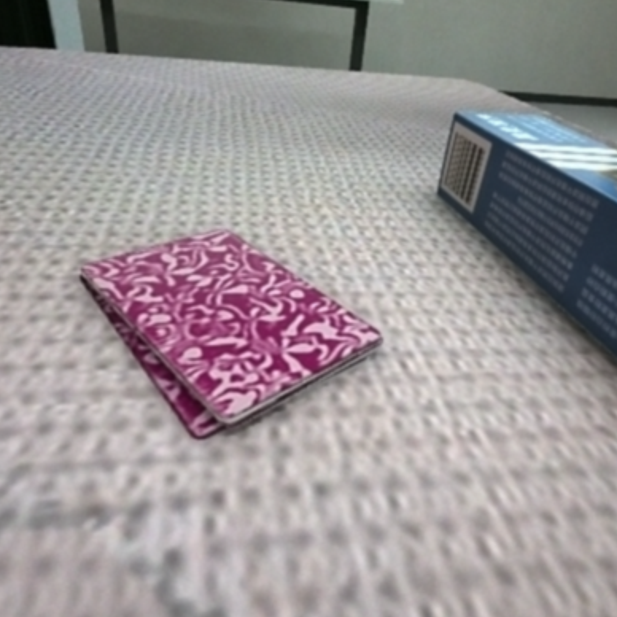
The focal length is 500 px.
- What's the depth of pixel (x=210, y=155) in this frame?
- 295 mm
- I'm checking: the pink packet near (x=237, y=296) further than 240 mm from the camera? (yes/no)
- No
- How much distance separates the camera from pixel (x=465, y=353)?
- 157 mm
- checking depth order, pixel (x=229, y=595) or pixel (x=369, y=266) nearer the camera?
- Pixel (x=229, y=595)
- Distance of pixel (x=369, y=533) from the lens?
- 105 mm
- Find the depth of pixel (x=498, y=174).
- 213 mm
